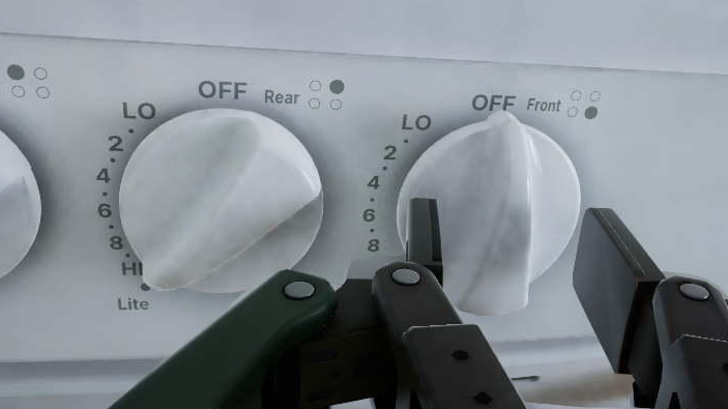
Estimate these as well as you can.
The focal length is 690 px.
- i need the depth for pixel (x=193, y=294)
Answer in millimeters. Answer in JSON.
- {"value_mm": 200}
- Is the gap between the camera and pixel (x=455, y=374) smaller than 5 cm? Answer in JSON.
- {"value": false}
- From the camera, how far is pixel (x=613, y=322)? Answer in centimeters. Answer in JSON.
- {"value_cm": 14.1}
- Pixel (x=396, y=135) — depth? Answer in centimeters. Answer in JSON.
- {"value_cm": 18.5}
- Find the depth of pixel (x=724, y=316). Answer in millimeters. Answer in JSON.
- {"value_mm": 114}
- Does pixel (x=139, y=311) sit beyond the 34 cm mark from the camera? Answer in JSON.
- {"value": false}
